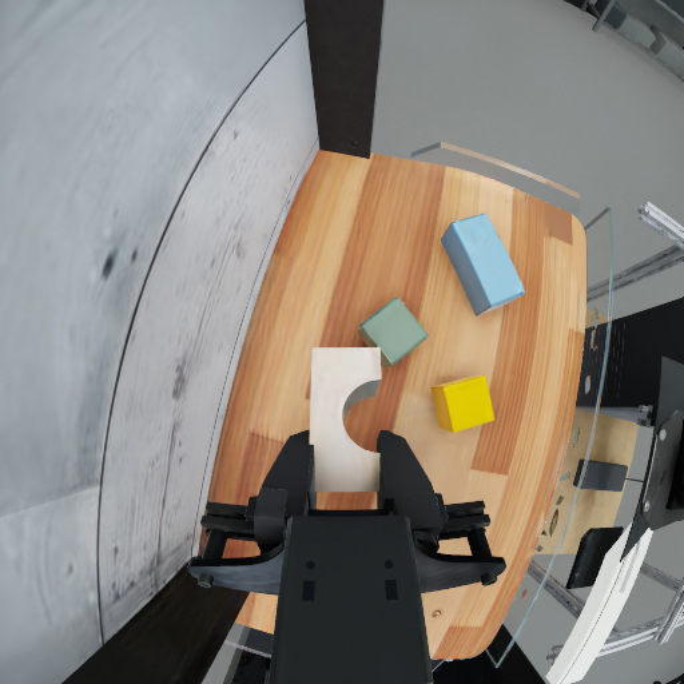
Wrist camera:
**So how far away from us is the blue block at column 496, row 274 in this picture? Give it in centimetres.**
Roughly 19.3 cm

**So how far away from us is the green cube at column 405, row 331 in this picture? Give it in centimetres.**
Roughly 18.9 cm

**So how far away from us is the yellow cube at column 453, row 405 in this picture? Give it in centimetres.**
Roughly 18.2 cm

**So how far away from us is the natural wood arch block at column 348, row 469 in this picture? Give it in centimetres.**
Roughly 12.3 cm

**So how far away from us is the point at column 489, row 330 in this picture? Give it in centimetres.**
Roughly 21.8 cm

**So how far away from us is the point at column 441, row 488 in this picture? Give it in centimetres.**
Roughly 20.3 cm

**Please identify which of the point at column 668, row 473 and the point at column 408, row 523 is nearest the camera.**
The point at column 408, row 523

